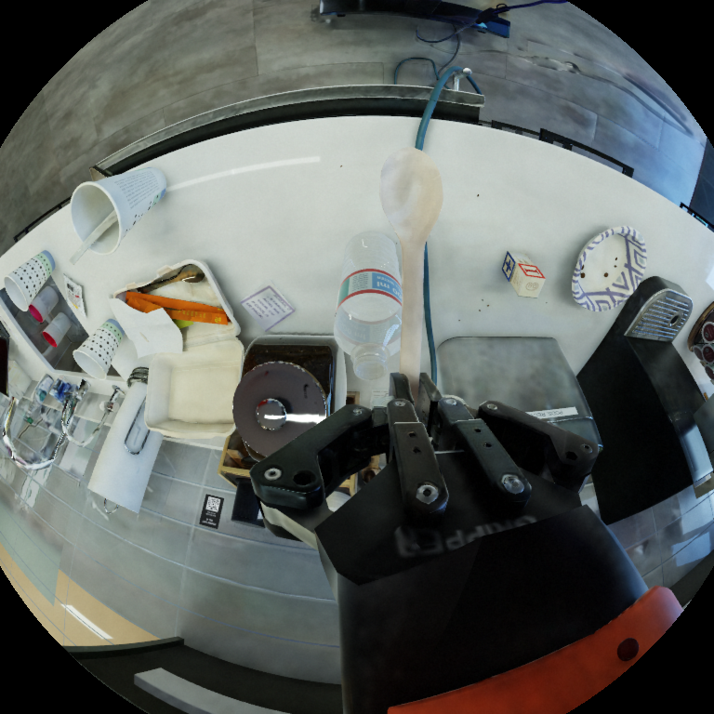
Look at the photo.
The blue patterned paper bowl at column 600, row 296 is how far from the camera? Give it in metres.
0.329 m

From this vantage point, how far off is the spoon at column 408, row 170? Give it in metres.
0.134 m

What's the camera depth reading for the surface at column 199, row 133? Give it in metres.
0.259 m

